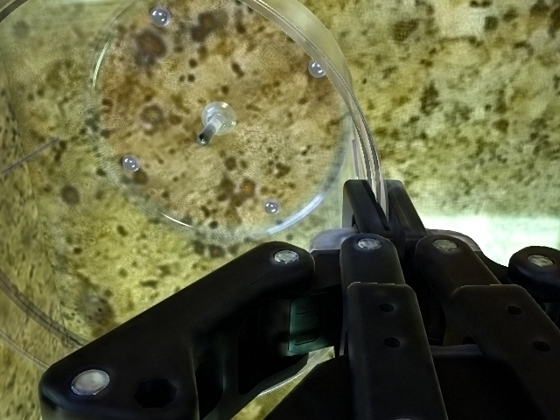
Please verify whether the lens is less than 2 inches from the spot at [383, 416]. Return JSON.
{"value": false}
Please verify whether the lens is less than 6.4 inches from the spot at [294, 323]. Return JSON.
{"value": true}
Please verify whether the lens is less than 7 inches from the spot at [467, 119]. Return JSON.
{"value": false}
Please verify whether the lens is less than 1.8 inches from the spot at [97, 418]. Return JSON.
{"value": false}
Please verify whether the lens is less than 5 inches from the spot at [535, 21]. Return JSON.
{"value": false}
